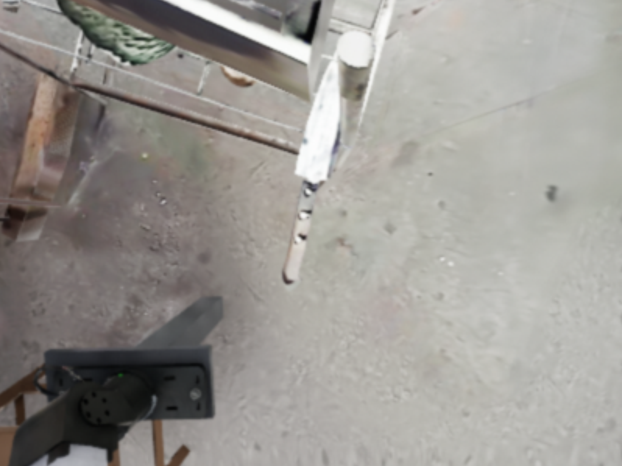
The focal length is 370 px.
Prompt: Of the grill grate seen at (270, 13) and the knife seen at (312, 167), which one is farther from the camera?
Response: The knife.

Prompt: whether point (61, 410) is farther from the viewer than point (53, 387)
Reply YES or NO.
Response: NO.

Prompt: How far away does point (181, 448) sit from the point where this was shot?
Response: 35.4 inches.

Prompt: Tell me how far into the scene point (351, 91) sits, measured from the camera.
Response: 8.0 inches.

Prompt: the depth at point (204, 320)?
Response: 29.1 inches.

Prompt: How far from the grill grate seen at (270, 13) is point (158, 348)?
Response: 17.9 inches.

